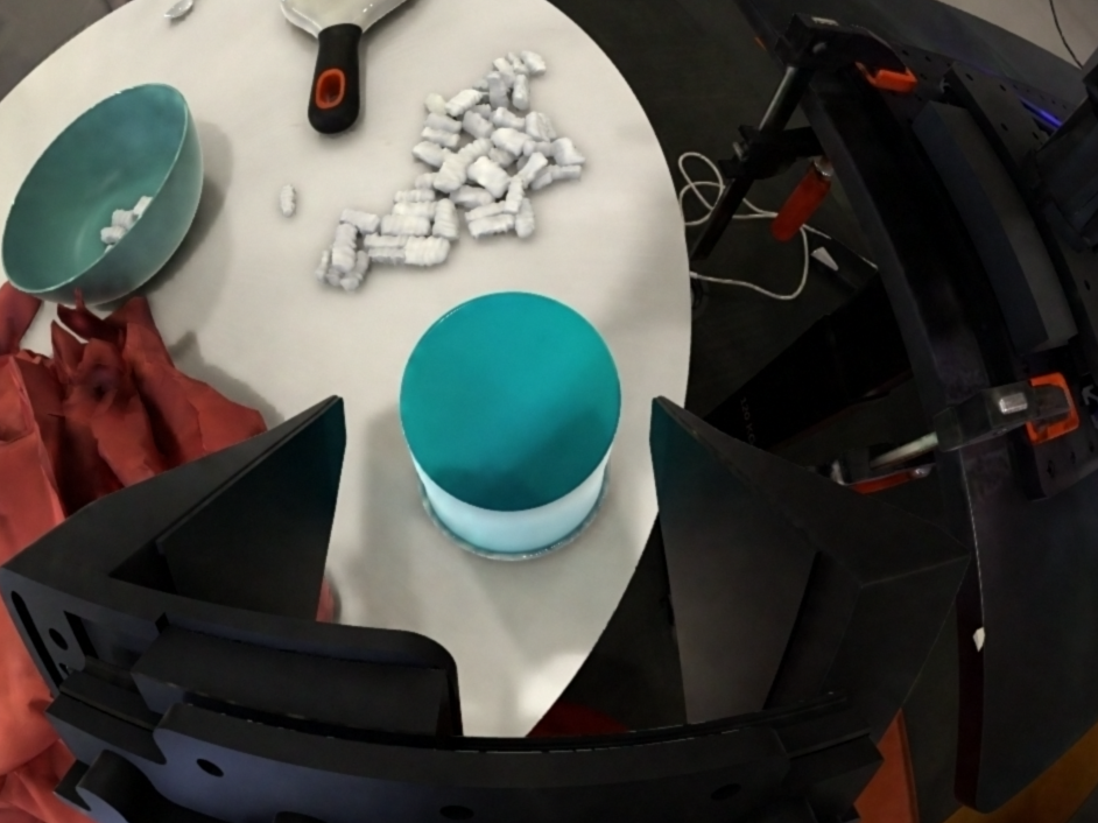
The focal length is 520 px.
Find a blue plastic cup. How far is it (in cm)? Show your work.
Pixel: (519, 358)
Endpoints: (402, 426), (617, 426)
Size in the image = 617 - 402 = 215 px
Actual size ≈ 5.8 cm
Depth = focal length · actual size / size in the image = 520 · 5.8 / 215 = 14.0 cm
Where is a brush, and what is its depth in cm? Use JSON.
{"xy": [347, 2], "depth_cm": 34.9}
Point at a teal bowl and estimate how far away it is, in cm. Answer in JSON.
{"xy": [47, 231], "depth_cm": 27.7}
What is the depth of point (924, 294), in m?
0.19
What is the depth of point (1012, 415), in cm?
12.5
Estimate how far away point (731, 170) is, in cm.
31.3
